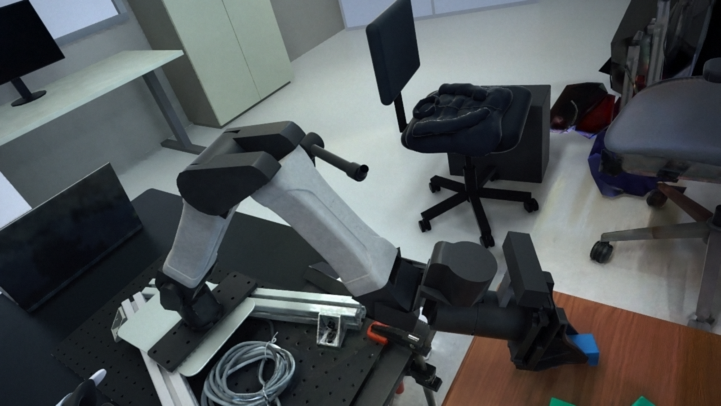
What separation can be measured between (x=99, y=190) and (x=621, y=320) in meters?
1.066

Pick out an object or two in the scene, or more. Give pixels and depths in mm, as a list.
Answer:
- black chair (390, 61): 1611 mm
- coiled grey cable (282, 371): 667 mm
- black rectangular panel (76, 221): 983 mm
- jacket (436, 114): 1681 mm

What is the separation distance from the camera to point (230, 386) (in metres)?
0.690

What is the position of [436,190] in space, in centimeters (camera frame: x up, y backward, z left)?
(6.4, -218.7, -38.5)

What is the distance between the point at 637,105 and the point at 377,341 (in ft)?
3.973

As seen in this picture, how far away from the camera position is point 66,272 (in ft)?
3.313

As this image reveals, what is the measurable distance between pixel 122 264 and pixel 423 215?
1.240 m

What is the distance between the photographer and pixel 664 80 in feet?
4.736

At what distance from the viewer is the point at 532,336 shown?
49.6 cm

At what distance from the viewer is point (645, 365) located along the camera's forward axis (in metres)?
0.556

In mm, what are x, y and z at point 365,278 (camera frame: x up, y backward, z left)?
(-87, -498, -6)

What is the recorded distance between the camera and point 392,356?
68.2 centimetres

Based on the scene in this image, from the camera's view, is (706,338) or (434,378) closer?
(706,338)

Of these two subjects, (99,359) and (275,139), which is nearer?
(275,139)

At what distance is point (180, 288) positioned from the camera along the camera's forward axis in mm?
646

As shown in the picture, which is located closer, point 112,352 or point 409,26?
point 112,352

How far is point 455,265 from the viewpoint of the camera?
0.463 meters

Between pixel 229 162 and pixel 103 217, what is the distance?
775 millimetres
